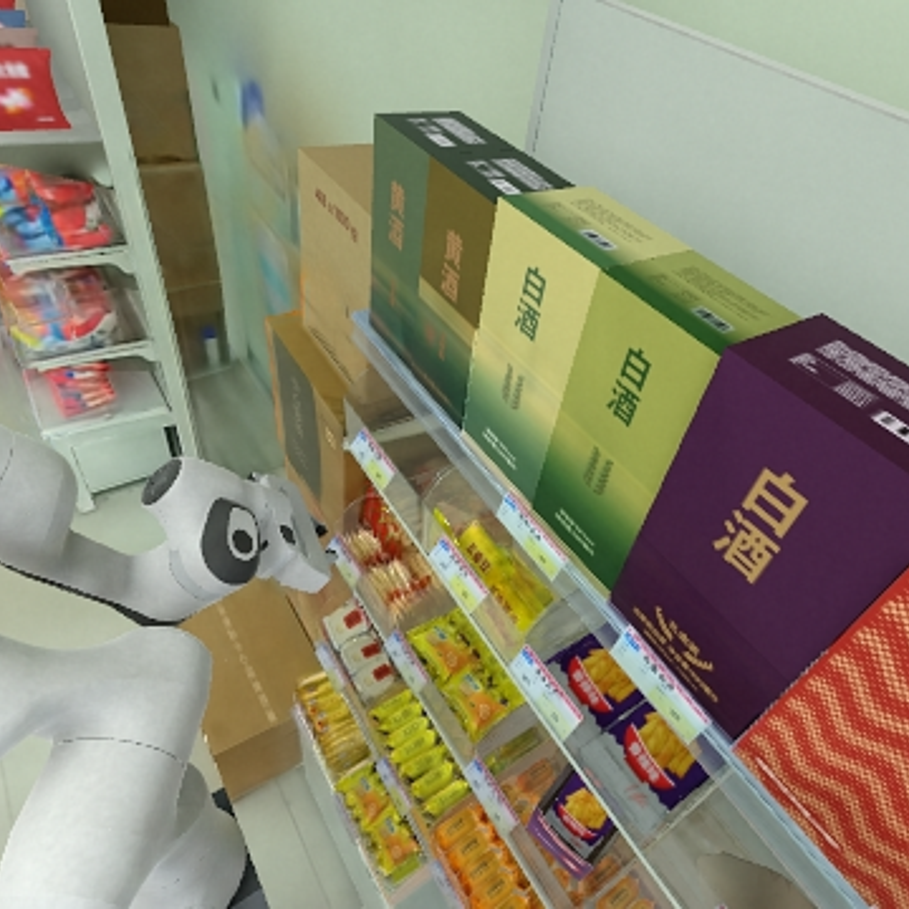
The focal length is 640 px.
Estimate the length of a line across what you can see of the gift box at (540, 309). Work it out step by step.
Actual span ≈ 30.7 cm
Edges: (462, 438), (610, 197)
Span in the image = sqrt((610 - 462)^2 + (438 - 197)^2) = 283 px
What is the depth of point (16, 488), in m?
0.572
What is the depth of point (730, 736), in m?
0.528
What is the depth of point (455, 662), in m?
1.054
